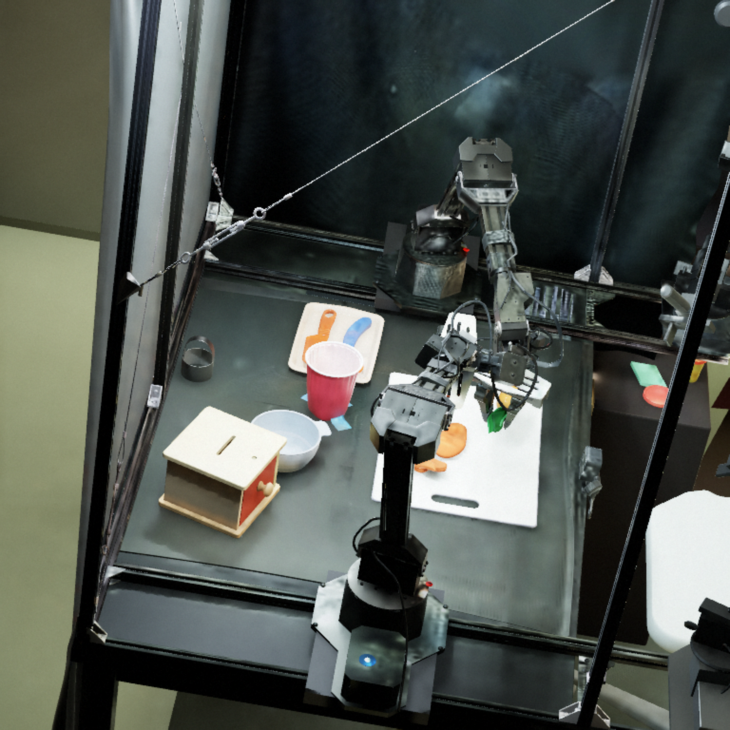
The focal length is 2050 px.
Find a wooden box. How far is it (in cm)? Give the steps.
Pixel: (229, 469)
Opposite edges: (199, 522), (243, 420)
Size in the image = √((243 - 199)² + (522 - 420)²) = 111 px
Actual size ≈ 18.3 cm
Depth = focal length × actual size / size in the image = 2050 × 18.3 / 111 = 338.0 cm
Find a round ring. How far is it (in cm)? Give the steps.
Pixel: (199, 355)
Opposite edges: (195, 381), (200, 336)
Size in the image = √((200 - 195)² + (381 - 336)²) = 45 px
Actual size ≈ 8.2 cm
Depth = focal length × actual size / size in the image = 2050 × 8.2 / 45 = 373.6 cm
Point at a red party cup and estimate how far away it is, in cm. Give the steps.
Pixel: (325, 396)
Opposite edges: (334, 341), (334, 417)
Size in the image = 417 - 341 = 76 px
Actual size ≈ 13.2 cm
Depth = focal length × actual size / size in the image = 2050 × 13.2 / 76 = 356.1 cm
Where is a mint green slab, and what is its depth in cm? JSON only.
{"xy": [644, 377], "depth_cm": 406.5}
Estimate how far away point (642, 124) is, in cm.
382.1
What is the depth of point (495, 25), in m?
3.74
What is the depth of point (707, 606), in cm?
305.8
